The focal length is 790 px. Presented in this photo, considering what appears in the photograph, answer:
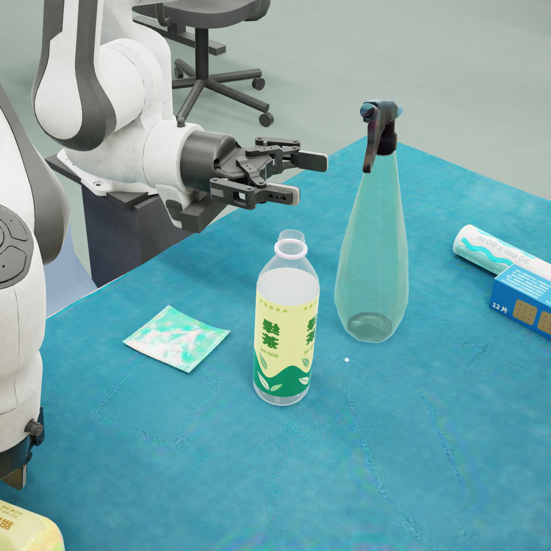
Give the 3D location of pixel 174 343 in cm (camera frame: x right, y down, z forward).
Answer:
(-12.4, 8.4, 96.3)

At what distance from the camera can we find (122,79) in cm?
90.8

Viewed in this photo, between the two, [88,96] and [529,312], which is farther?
[529,312]

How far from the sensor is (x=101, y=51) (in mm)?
923

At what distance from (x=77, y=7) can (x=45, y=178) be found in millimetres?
307

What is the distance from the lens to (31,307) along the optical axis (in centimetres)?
50.6

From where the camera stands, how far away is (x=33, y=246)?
50.5 centimetres

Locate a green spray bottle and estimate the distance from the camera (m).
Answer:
(375, 302), 0.933 m

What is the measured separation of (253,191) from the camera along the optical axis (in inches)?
34.94

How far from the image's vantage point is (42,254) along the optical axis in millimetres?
613

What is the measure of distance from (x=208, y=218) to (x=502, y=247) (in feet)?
1.358

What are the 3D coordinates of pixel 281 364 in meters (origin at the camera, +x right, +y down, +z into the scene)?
(0.006, 0.096, 0.849)

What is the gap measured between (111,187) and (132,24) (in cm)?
26.0

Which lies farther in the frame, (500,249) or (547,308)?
(500,249)

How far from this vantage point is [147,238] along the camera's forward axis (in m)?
1.269

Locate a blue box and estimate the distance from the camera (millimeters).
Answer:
(533, 295), 1003 millimeters

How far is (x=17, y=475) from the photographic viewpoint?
2.364 feet

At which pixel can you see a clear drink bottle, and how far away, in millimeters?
[280,331], 822 millimeters

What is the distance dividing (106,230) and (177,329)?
389mm

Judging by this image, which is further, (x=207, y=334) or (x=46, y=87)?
(x=207, y=334)

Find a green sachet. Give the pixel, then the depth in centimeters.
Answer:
(178, 329), 98.6 centimeters
